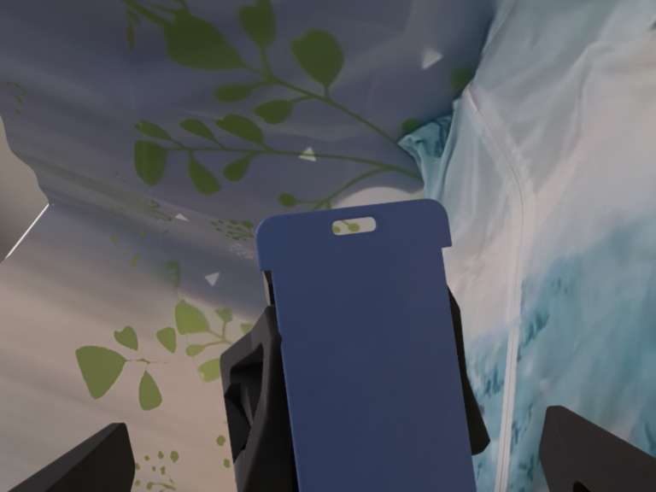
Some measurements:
Please report the left/right offset of the blue badge cover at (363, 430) from the gripper.
=> Right 1.0 centimetres
Current distance from fingertips to the surface at (635, 381)?
=> 19.3 centimetres
Give me the fingertip distance to the surface at (272, 390).
=> 6.6 centimetres
Should the TCP slide left or right to align with the surface at (519, 190)?
=> Right
How far ahead of your fingertips is the blue badge cover, counting only the way the gripper faces?
=> 4.4 centimetres
Along the gripper's pointing direction, how far is the fingertip plane from the surface at (519, 190)?
=> 35.4 centimetres
